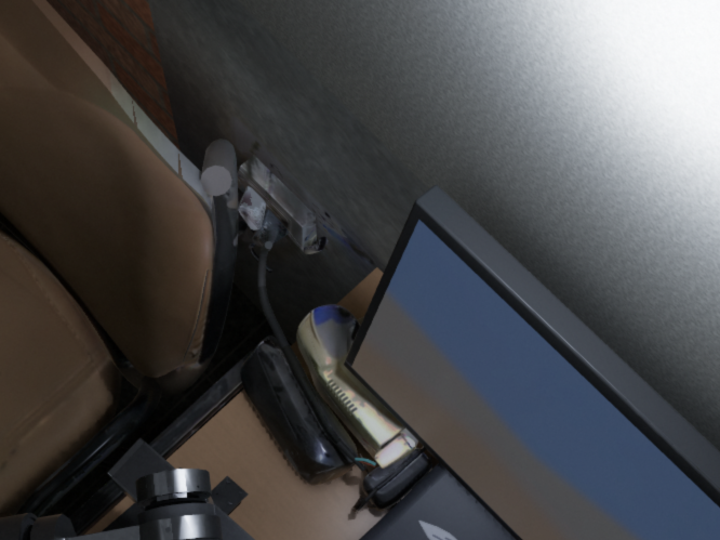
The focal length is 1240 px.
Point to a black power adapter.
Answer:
(383, 500)

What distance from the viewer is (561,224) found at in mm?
977

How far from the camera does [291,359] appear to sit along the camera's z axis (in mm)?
1302

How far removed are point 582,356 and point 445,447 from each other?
288 millimetres

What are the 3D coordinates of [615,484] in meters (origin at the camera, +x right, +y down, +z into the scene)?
(0.207, 0.174, 1.012)

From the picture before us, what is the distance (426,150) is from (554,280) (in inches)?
6.22

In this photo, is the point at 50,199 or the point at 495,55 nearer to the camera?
the point at 495,55

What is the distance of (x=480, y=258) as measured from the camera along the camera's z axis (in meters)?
0.97

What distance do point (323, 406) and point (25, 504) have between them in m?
0.35

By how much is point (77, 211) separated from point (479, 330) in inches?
28.46

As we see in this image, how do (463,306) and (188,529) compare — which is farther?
(463,306)

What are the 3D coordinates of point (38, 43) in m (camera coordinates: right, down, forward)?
(-0.382, -0.268, 1.473)

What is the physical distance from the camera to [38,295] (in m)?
1.67

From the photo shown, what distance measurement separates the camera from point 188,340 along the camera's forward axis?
1460 millimetres

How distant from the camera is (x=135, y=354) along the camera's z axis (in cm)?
150.8

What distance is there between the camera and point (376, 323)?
3.780ft

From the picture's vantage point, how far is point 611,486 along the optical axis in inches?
40.12

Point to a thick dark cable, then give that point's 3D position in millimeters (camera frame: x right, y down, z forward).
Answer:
(266, 310), at (-100, 43, 1332)

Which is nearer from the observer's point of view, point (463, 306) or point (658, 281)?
point (658, 281)
